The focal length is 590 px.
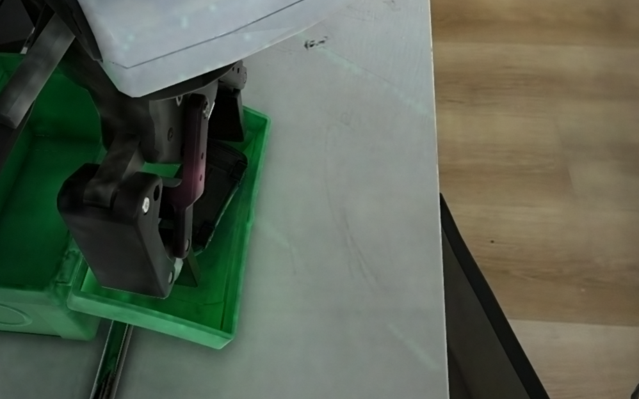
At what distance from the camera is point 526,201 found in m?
1.096

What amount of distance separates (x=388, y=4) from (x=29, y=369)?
34.7cm

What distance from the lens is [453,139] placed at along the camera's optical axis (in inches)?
46.55

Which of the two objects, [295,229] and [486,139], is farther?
[486,139]

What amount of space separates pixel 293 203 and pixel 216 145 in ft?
0.180

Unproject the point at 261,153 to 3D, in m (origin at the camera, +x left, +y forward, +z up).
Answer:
(0.032, 0.324, 0.025)

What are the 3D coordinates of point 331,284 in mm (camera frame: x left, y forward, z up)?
(-6, 310, -45)

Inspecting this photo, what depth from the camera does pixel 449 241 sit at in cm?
46.0

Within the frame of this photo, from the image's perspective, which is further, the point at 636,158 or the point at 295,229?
the point at 636,158

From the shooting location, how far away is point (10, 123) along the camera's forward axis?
132mm

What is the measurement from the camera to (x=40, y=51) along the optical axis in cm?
14.0

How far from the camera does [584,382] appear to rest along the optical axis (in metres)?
0.899

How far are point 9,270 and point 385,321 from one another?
196 millimetres

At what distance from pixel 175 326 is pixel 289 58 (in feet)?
0.737

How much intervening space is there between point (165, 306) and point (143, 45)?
0.694 ft

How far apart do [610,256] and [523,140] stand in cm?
28.1

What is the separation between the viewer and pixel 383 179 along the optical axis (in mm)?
353

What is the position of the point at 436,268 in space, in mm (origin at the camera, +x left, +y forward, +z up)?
(-62, 318, -37)

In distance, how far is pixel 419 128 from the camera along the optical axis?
0.378 meters

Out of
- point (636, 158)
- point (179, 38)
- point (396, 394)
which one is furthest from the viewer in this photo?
point (636, 158)

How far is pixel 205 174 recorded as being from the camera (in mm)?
315

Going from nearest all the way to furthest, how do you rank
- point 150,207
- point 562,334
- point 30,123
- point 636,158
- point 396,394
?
point 150,207 < point 396,394 < point 30,123 < point 562,334 < point 636,158

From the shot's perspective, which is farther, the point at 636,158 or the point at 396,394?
the point at 636,158
